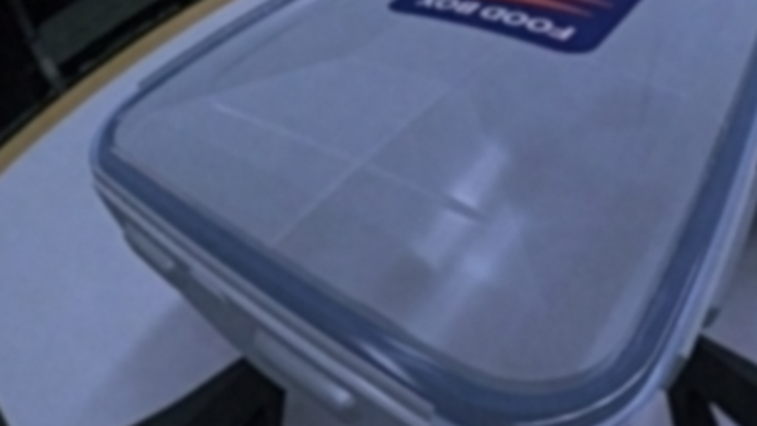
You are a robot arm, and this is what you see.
The gap between the jaw tips and the point at (38, 189) is about 11.8 in.
The estimated depth of the point at (8, 259) from the camera is 8.8 in.
Relative to my fingers, the point at (8, 259) is on my left.
